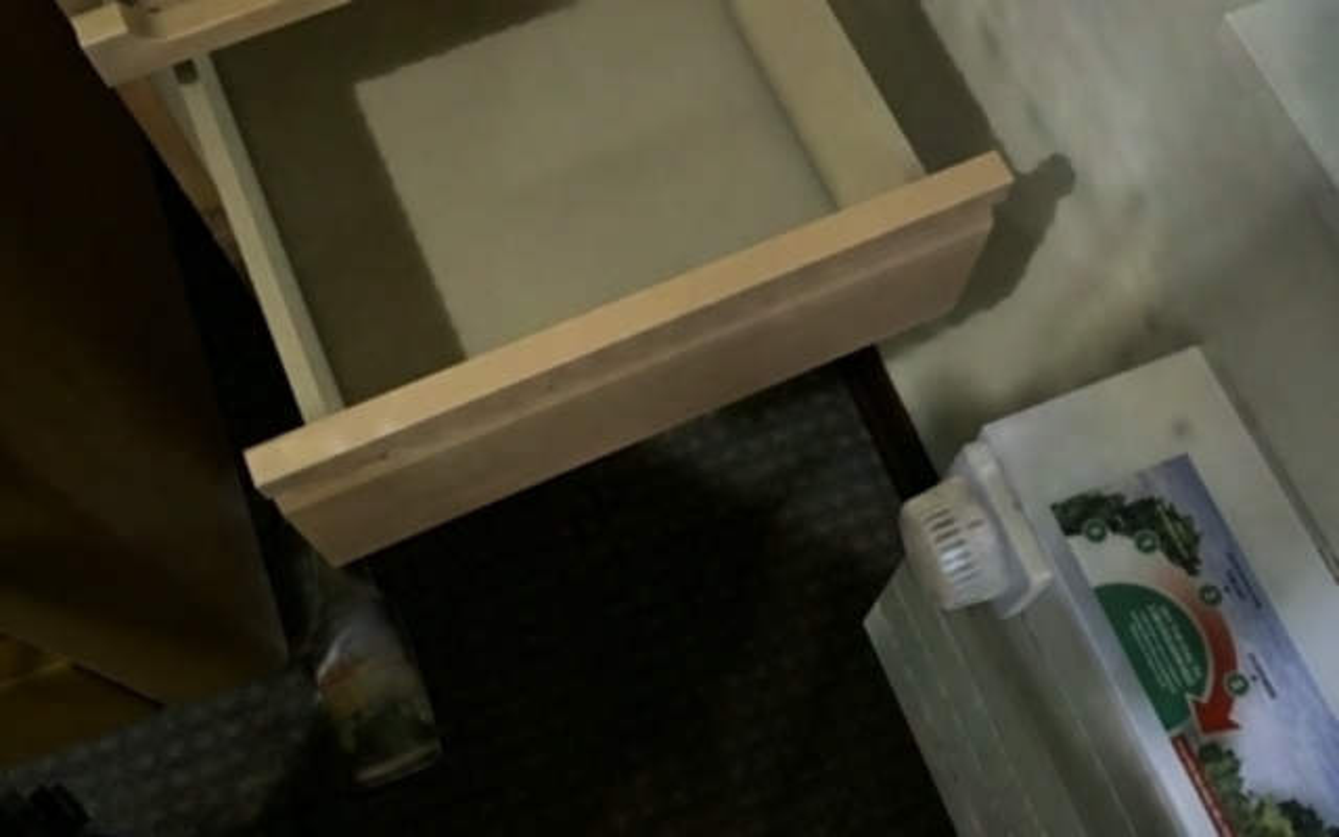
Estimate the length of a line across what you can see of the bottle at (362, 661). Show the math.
Real span ≈ 8.6 cm
Edges: (316, 673), (412, 649)
Apparent span = √((412 − 316)² + (673 − 649)²) = 99 px
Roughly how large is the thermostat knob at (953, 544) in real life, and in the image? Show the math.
Real span ≈ 6.2 cm
Edges: (926, 489), (982, 600)
Apparent span = √((982 − 926)² + (600 − 489)²) = 124 px
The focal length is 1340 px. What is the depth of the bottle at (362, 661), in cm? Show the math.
Distance from the camera = focal length × real span ÷ apparent span = 1340 × 8.6 ÷ 99 = 116.4 cm
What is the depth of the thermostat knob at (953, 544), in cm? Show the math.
Distance from the camera = focal length × real span ÷ apparent span = 1340 × 6.2 ÷ 124 = 67.0 cm
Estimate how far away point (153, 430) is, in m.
0.935
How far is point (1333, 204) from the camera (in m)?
0.529
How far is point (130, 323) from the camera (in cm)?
97.8
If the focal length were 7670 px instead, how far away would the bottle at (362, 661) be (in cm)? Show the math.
Distance from the camera = focal length × real span ÷ apparent span = 7670 × 8.6 ÷ 99 = 666.3 cm
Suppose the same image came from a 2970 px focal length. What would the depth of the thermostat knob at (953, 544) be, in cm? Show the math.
Distance from the camera = focal length × real span ÷ apparent span = 2970 × 6.2 ÷ 124 = 148.5 cm
